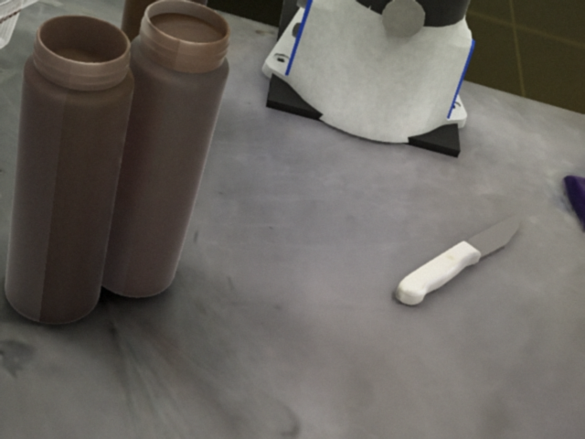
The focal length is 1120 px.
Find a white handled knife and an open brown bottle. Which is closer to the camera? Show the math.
White handled knife: at (409, 295), depth ≈ 78.0 cm
Open brown bottle: at (61, 117), depth ≈ 58.3 cm
Compare the depths: 58.3 < 78.0
Closer to the camera: open brown bottle
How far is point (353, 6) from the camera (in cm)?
90.7
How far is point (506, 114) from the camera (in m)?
1.048
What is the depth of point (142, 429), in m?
0.635
